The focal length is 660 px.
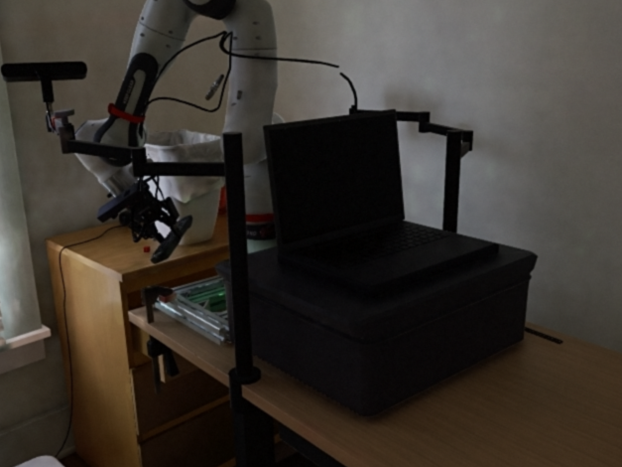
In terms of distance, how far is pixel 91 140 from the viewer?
1544 mm

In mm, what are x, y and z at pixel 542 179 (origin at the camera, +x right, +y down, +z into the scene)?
(587, -137, 1711)

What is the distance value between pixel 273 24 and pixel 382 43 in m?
0.640

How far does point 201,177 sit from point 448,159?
2.253 ft

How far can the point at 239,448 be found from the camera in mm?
1781

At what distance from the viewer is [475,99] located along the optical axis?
5.917ft

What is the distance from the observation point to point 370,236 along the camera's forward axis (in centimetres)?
133.7

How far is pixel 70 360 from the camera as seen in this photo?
2.014 m

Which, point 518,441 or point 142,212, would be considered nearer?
point 518,441

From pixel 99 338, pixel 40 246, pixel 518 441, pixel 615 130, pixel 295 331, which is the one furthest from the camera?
pixel 40 246

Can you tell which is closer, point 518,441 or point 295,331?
point 518,441

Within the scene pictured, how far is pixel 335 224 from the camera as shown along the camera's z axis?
4.364ft

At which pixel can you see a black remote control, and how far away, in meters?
(164, 252), 1.588 meters

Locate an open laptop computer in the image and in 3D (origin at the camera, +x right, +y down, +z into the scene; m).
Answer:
[375, 249], at (0.122, 0.032, 1.260)

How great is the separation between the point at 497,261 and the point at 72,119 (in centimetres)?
138.1

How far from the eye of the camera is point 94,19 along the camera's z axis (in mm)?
2004

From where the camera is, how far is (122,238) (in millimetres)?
1956

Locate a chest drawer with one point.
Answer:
(194, 450)

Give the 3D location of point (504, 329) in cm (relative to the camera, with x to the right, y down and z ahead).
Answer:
(36.6, 18.2, 126.5)

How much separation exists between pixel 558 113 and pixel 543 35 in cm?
19.2
